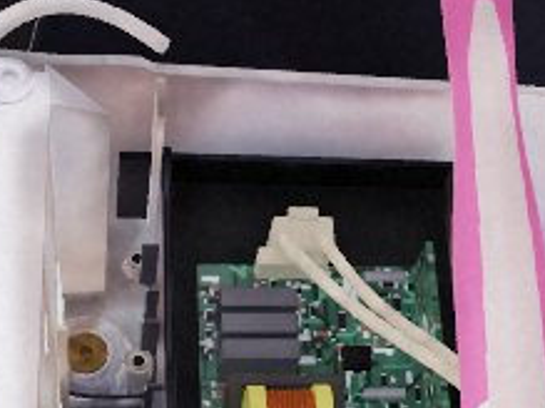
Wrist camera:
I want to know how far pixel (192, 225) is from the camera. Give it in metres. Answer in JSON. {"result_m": 0.304}
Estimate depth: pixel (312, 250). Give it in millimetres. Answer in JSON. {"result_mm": 289}
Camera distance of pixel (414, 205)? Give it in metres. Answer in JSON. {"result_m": 0.313}
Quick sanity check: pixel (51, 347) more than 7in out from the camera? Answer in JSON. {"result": true}
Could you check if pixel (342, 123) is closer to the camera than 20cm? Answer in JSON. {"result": false}
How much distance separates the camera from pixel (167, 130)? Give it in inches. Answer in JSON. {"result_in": 11.8}
